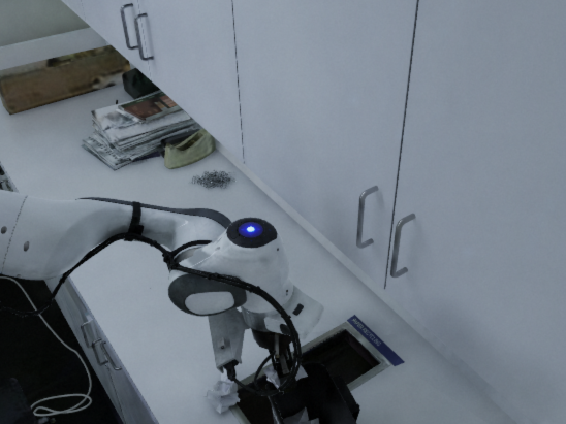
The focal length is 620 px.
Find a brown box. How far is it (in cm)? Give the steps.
Position in the image: (96, 74)
Edges: (57, 56), (69, 97)
Size in pixels = √((69 - 57)² + (97 - 56)²) = 43 px
Physical size ≈ 15.0 cm
Depth = focal length × physical size / size in pixels = 620 × 15.0 / 43 = 216.3 cm
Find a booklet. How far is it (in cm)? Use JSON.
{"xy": [142, 108], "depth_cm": 205.1}
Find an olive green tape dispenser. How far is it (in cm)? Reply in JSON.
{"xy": [203, 137], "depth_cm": 200.9}
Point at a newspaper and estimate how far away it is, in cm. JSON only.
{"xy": [92, 148], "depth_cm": 203.6}
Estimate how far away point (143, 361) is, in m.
1.392
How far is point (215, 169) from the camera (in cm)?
198.4
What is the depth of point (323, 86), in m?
0.889
